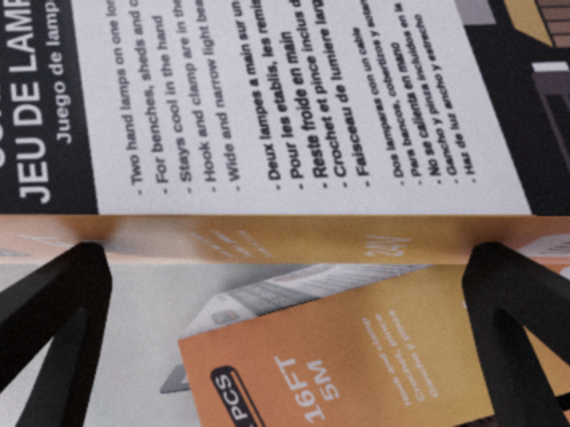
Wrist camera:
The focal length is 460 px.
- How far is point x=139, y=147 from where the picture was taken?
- around 75 millimetres
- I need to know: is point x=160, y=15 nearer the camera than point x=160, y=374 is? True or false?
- true
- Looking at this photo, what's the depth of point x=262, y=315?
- around 156 millimetres
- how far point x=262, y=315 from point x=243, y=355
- around 15 millimetres
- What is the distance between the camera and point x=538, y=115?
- around 79 millimetres
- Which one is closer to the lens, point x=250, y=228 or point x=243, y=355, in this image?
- point x=250, y=228
